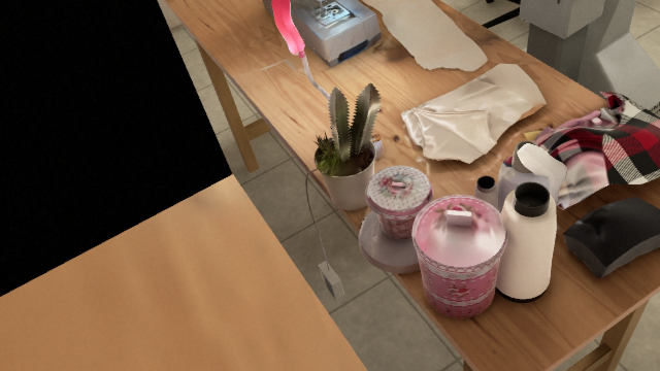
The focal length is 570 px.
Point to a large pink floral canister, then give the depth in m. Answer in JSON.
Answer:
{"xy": [468, 238], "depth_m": 0.829}

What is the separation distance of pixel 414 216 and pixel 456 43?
65.2cm

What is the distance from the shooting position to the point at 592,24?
68.87 inches

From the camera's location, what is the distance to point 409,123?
1.25 m

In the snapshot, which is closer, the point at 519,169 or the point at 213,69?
the point at 519,169

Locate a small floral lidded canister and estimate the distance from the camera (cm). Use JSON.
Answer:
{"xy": [387, 197], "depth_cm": 97.9}

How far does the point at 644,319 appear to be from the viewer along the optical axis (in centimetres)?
168.0

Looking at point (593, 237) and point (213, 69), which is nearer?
point (593, 237)

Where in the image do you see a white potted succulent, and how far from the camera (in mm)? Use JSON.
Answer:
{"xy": [349, 171], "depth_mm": 1062}

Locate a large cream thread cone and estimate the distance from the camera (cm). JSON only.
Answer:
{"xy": [527, 208], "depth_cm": 80.1}

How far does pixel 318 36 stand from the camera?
141.9 centimetres

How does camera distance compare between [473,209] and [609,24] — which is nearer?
[473,209]

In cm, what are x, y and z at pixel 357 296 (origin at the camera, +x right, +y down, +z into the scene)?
(9.1, 36.9, 189.3)

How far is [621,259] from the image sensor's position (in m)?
0.91

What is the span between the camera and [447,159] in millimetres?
1174

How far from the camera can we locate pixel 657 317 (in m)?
1.68

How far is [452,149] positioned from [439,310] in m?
0.36

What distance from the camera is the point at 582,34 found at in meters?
1.63

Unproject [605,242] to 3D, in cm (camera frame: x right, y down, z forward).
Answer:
(43.9, 9.1, 90.6)

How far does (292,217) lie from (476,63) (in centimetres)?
102.3

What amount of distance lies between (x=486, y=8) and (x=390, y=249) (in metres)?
2.19
